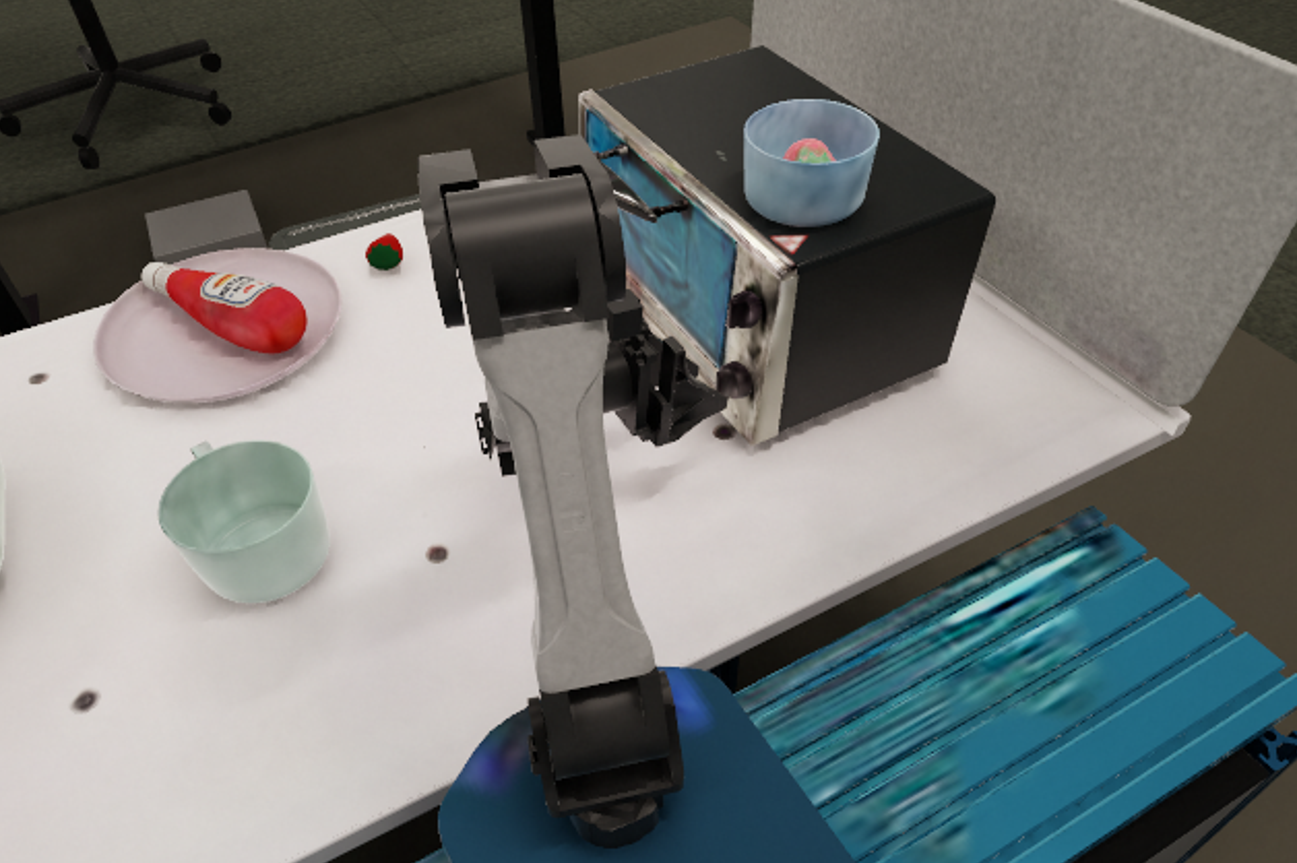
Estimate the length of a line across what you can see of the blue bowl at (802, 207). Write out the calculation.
True span ≈ 10.4 cm
Edge pixels: (743, 163), (871, 163)
Span in pixels = 871 - 743 = 128 px
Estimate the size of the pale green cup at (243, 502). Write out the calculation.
True span ≈ 14.3 cm
Edge pixels: (243, 439), (243, 602)
Span in pixels = 602 - 439 = 163 px
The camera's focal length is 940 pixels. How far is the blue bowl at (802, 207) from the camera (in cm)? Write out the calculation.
Distance from the camera = focal length × true span / span in pixels = 940 × 10.4 / 128 = 76.4 cm
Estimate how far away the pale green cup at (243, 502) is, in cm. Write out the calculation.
Distance from the camera = focal length × true span / span in pixels = 940 × 14.3 / 163 = 82.5 cm
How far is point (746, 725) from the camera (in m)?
0.623
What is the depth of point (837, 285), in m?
0.806
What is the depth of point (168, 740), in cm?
73.4
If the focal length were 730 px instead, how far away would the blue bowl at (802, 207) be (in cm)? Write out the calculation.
Distance from the camera = focal length × true span / span in pixels = 730 × 10.4 / 128 = 59.3 cm
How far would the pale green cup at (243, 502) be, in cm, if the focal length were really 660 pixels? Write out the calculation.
Distance from the camera = focal length × true span / span in pixels = 660 × 14.3 / 163 = 57.9 cm
